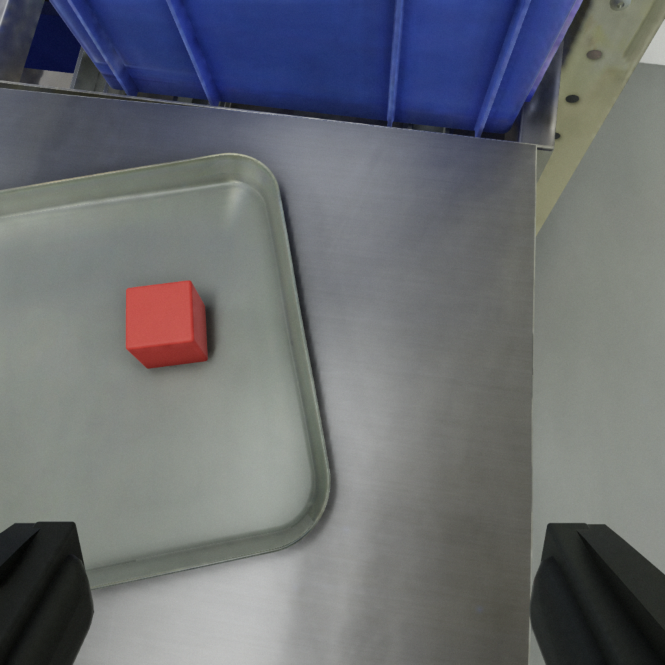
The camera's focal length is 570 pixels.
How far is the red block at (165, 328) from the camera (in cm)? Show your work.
Actual size: about 4.9 cm
Edges: (160, 283), (170, 365)
Size in the image = sqrt((170 - 160)^2 + (365 - 283)^2) = 83 px
Distance from the camera = focal length * actual size / size in the image = 570 * 4.9 / 83 = 33.7 cm
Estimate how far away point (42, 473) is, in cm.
32.2
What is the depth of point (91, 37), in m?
0.382
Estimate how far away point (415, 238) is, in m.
0.375
